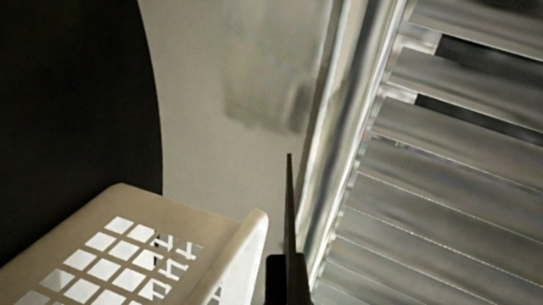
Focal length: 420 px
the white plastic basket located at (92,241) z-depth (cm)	32.6
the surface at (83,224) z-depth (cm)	27.7
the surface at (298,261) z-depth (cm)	12.8
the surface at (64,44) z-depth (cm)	23.5
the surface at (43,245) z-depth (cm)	25.9
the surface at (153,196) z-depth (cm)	30.9
